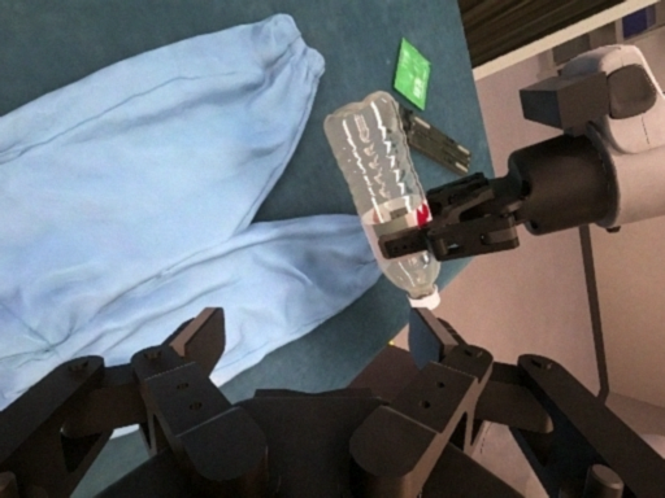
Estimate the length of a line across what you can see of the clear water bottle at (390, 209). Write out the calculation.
Real span ≈ 19.5 cm
Endpoints: (355, 102), (420, 298)
Apparent span = √((420 - 355)² + (298 - 102)²) = 206 px
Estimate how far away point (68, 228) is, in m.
0.29
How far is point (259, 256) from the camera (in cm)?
39.7
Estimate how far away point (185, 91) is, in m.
0.33
